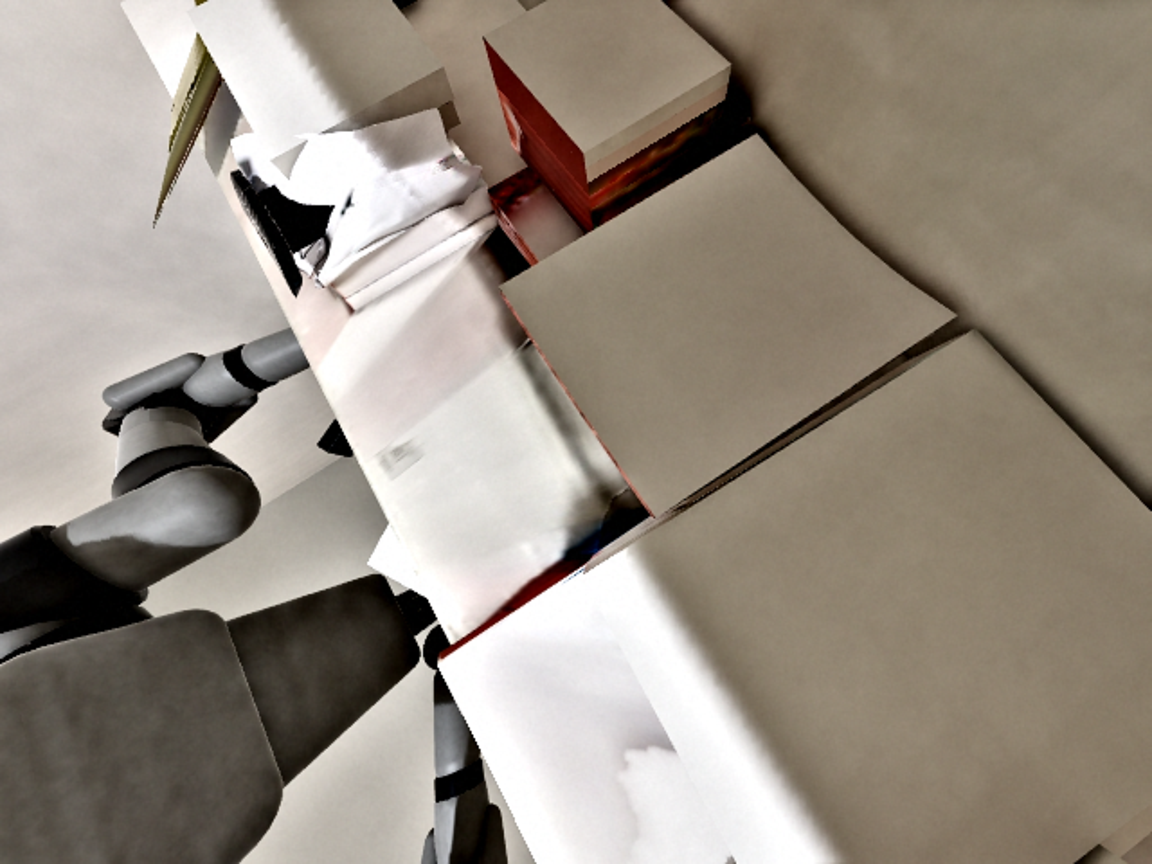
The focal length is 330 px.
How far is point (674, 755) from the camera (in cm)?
23.0
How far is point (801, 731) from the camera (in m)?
0.165
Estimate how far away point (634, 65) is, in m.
0.237
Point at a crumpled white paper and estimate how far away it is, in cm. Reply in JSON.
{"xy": [387, 173], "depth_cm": 27.6}
